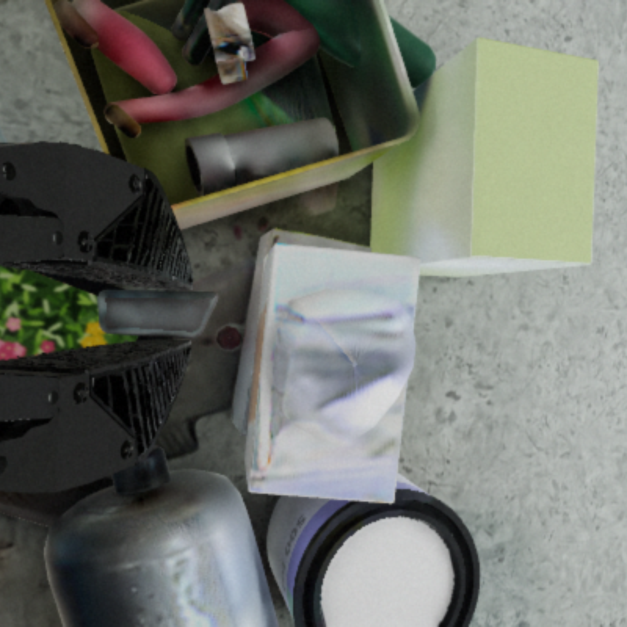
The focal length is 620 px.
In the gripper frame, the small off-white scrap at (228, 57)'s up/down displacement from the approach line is 112mm up.
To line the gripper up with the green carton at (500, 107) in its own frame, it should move 107mm right and 85mm up.
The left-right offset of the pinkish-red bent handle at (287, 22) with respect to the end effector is 8mm right.
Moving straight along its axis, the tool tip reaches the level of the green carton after 70mm.
